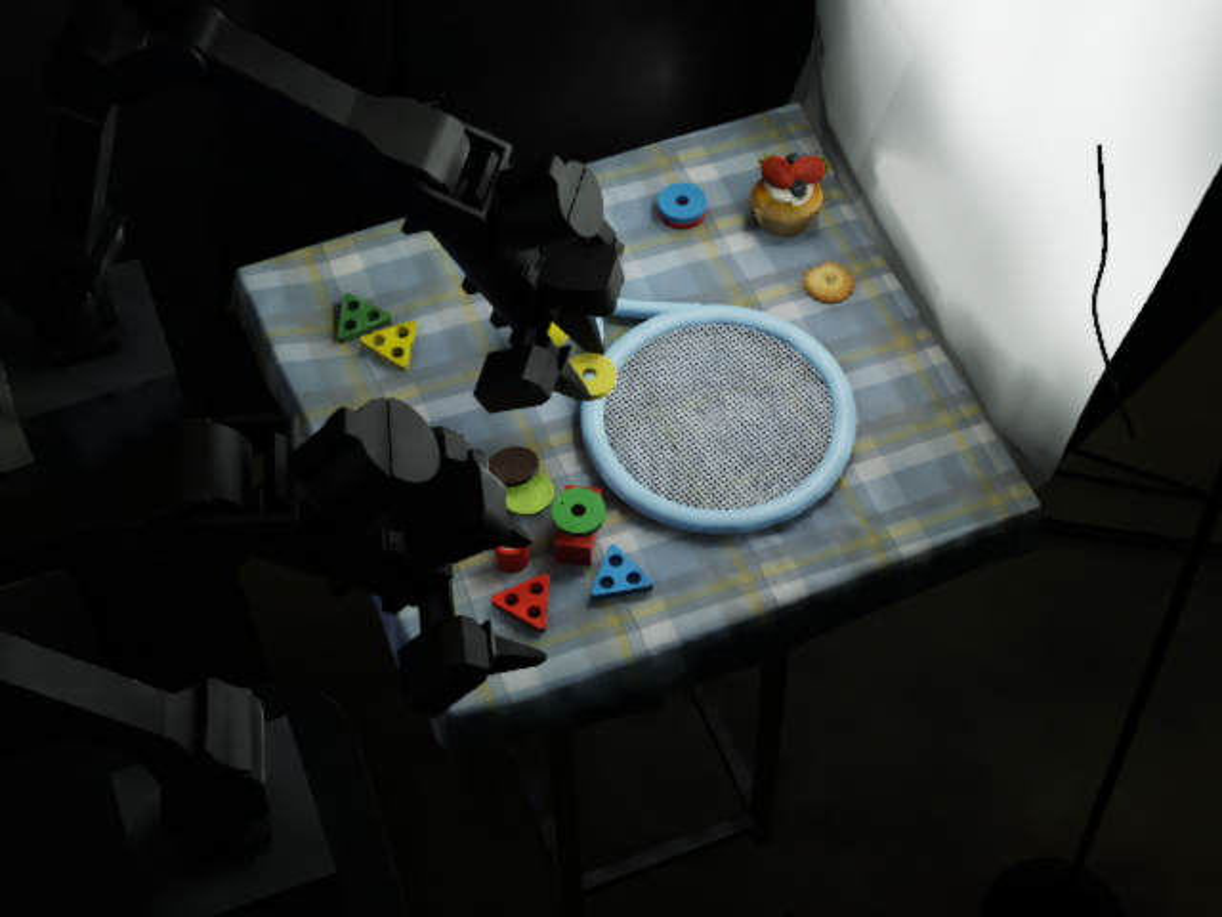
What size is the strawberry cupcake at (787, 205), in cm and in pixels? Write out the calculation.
Real size ≈ 7.6 cm
Edges: (785, 238), (792, 153)
Size in pixels = √((792 - 785)² + (238 - 153)²) = 85 px
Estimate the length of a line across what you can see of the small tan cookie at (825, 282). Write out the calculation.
Real size ≈ 4.5 cm
Edges: (804, 282), (854, 282)
Size in pixels = 854 - 804 = 50 px
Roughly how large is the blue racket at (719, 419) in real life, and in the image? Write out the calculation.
Real size ≈ 23.1 cm
Edges: (580, 410), (855, 428)
Size in pixels = √((855 - 580)² + (428 - 410)²) = 276 px
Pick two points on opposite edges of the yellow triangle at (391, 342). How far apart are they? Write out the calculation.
Real size ≈ 4.2 cm
Edges: (366, 336), (412, 347)
Size in pixels = √((412 - 366)² + (347 - 336)²) = 47 px
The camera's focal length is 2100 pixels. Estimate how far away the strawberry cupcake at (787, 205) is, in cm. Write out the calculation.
Depth = focal length × real size / size in pixels = 2100 × 7.6 / 85 = 187.8 cm
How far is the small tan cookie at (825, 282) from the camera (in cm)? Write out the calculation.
Depth = focal length × real size / size in pixels = 2100 × 4.5 / 50 = 189.0 cm
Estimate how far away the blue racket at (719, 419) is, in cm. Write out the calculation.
Depth = focal length × real size / size in pixels = 2100 × 23.1 / 276 = 175.8 cm
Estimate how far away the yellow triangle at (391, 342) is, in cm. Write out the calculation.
Depth = focal length × real size / size in pixels = 2100 × 4.2 / 47 = 187.7 cm
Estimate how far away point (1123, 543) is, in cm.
252.8
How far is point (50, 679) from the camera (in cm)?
137.9
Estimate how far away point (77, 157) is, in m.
1.62
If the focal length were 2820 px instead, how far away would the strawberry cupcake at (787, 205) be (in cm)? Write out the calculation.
Depth = focal length × real size / size in pixels = 2820 × 7.6 / 85 = 252.1 cm
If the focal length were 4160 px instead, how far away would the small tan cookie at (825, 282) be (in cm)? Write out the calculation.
Depth = focal length × real size / size in pixels = 4160 × 4.5 / 50 = 374.4 cm
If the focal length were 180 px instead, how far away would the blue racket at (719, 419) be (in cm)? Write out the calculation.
Depth = focal length × real size / size in pixels = 180 × 23.1 / 276 = 15.1 cm
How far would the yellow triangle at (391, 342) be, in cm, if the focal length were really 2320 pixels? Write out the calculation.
Depth = focal length × real size / size in pixels = 2320 × 4.2 / 47 = 207.3 cm
